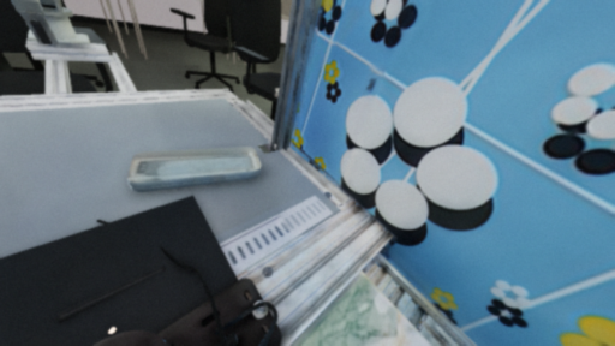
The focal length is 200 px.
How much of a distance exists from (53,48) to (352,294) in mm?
847

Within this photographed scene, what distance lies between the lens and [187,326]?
17.0cm

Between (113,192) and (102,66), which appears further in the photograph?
(102,66)

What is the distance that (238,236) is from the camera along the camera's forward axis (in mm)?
253

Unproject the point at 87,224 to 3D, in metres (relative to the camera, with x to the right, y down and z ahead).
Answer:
(-0.250, 0.058, 0.222)

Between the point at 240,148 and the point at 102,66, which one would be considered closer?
the point at 240,148

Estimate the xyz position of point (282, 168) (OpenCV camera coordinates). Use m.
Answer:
(-0.047, -0.008, 0.373)

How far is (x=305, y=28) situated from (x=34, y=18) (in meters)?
0.469

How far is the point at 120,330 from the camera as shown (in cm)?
16.3

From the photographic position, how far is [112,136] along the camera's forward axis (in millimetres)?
334

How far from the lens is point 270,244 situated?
0.834ft

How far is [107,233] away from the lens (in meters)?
0.216

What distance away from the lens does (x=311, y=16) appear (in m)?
0.289

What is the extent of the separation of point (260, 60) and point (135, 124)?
3.414ft

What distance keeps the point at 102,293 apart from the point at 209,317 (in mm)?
97

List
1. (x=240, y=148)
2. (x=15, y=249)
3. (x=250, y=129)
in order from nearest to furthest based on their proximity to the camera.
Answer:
(x=15, y=249) < (x=240, y=148) < (x=250, y=129)

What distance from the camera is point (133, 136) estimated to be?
1.136ft

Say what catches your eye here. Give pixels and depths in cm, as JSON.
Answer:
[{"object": "grey case", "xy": [166, 169], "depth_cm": 28.0}]
